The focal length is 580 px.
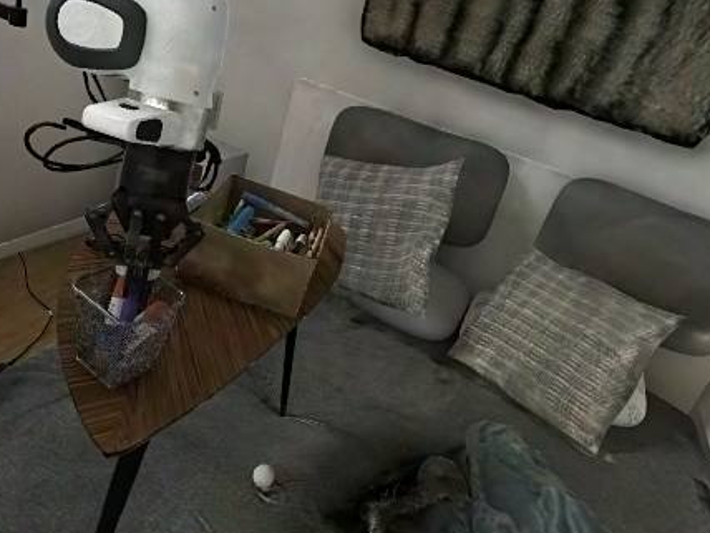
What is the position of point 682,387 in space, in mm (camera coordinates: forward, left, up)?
(1957, -1039, -380)

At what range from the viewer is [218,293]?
34.92 inches

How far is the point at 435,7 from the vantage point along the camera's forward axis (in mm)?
1929

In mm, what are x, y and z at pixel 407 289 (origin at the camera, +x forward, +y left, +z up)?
(1604, -139, -60)

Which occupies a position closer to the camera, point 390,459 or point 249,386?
point 390,459

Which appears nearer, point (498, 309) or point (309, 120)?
point (498, 309)

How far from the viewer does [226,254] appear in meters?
0.86

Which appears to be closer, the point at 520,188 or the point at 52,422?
the point at 52,422

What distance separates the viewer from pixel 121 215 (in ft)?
2.02

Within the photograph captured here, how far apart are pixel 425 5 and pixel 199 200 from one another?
4.102 feet

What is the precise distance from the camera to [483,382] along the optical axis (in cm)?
172.1

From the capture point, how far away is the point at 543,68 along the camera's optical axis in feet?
6.14

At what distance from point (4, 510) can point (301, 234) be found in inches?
26.84

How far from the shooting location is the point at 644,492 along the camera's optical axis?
1523mm

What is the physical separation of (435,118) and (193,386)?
5.300 ft

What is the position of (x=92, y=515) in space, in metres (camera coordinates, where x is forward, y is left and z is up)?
(1.017, 0.457, -0.429)

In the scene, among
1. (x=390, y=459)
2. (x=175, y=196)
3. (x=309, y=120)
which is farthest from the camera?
(x=309, y=120)

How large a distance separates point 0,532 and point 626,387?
1.45 m

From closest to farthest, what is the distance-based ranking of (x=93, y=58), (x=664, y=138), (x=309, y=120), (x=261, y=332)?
(x=93, y=58) < (x=261, y=332) < (x=664, y=138) < (x=309, y=120)

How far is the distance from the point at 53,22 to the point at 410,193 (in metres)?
1.23

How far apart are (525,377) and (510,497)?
0.40 m

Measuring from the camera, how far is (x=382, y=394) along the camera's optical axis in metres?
1.54

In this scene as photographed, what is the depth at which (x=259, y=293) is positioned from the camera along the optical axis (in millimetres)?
882
